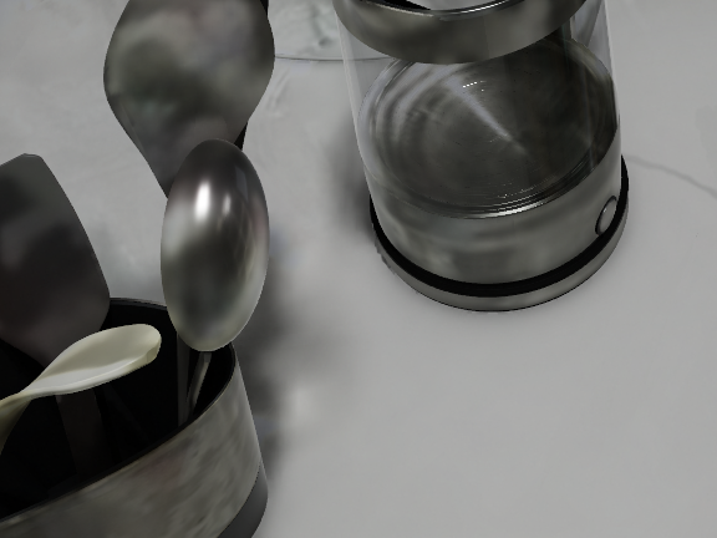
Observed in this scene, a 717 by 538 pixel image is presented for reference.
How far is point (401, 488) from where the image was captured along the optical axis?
0.616 metres

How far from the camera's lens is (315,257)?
717 mm

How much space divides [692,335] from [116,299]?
31.8cm

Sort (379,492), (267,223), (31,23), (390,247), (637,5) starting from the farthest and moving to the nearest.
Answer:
(31,23), (637,5), (390,247), (379,492), (267,223)

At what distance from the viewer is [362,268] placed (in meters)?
0.705

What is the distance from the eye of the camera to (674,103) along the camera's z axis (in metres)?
0.732

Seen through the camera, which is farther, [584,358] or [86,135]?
[86,135]

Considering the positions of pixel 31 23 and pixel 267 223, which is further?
pixel 31 23

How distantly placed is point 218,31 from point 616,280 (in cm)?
32.0

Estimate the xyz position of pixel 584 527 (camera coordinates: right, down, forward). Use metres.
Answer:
(0.116, 0.133, 0.584)

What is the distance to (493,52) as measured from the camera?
0.515 metres

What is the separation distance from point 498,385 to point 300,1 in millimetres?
367

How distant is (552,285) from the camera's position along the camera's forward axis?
0.652 metres

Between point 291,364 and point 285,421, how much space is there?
0.125ft

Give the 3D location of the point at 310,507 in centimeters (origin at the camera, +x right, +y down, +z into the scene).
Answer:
(-2.6, 13.1, 62.0)

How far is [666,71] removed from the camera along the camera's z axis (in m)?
0.749

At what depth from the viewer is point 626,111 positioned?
736 mm

